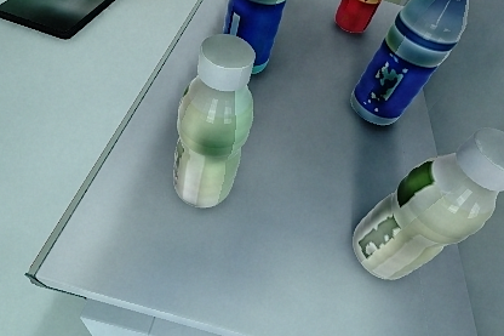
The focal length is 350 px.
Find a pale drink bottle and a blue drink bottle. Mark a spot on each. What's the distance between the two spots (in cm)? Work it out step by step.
Pale drink bottle: at (445, 197), depth ≈ 24.7 cm
Blue drink bottle: at (424, 32), depth ≈ 37.3 cm
Offset in the image plane ≈ 15.6 cm
Depth offset = 37.3 - 24.7 = 12.6 cm
Total distance = √(offset in the image plane² + depth offset²) = √(15.6² + 12.6²) = 20.1 cm
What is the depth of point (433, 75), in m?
0.542
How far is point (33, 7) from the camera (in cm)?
73.3
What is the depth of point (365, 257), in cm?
33.0
